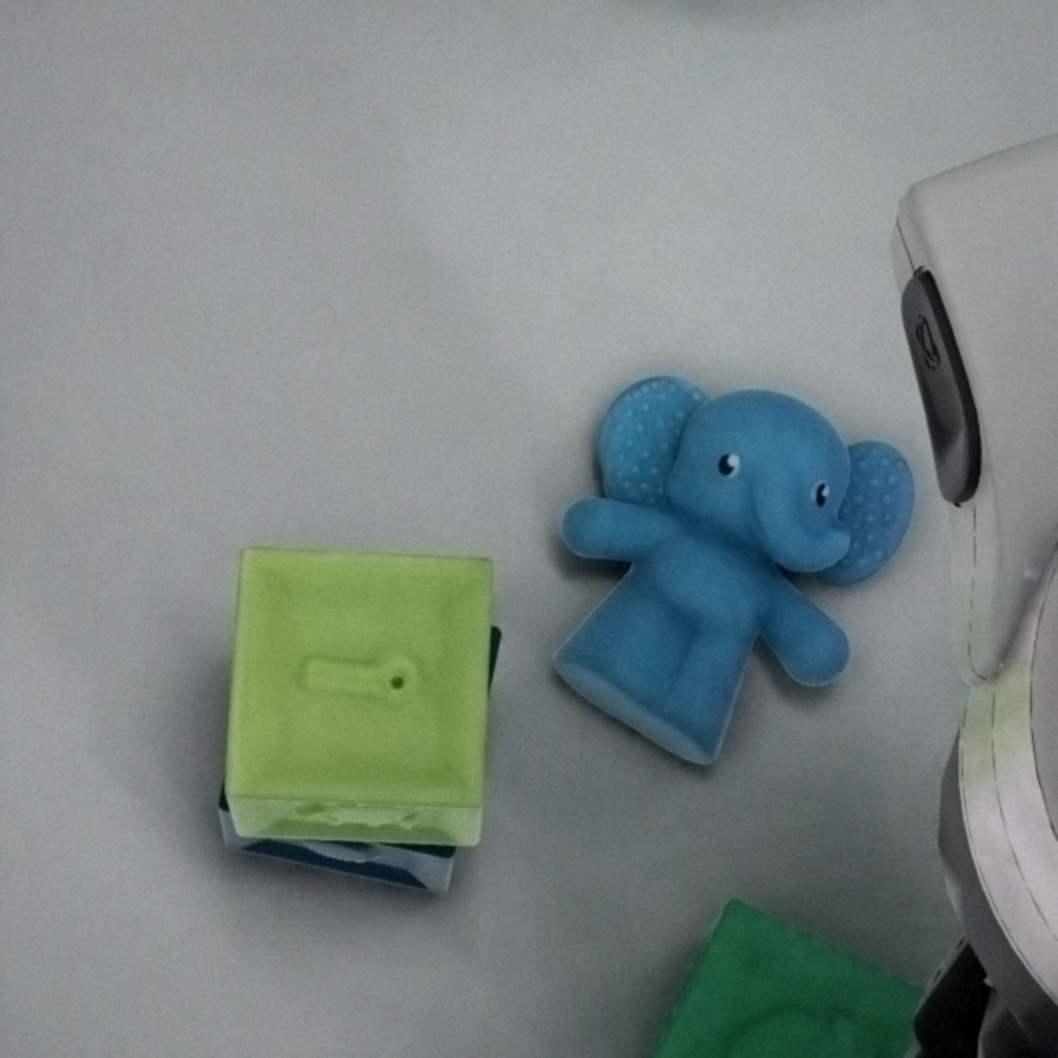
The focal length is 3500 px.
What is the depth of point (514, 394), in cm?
86.1
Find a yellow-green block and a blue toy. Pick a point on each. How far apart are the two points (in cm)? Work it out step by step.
Yellow-green block: pixel (375, 747), depth ~ 73.1 cm
Blue toy: pixel (744, 515), depth ~ 82.5 cm
Gap in the image plane ~ 9.6 cm
Depth gap = 82.5 - 73.1 = 9.4 cm
Distance = sqrt(gap in the image plane**2 + depth gap**2) = sqrt(9.6**2 + 9.4**2) = 13.4 cm
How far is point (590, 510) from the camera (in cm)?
82.3
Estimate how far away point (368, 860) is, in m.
0.81
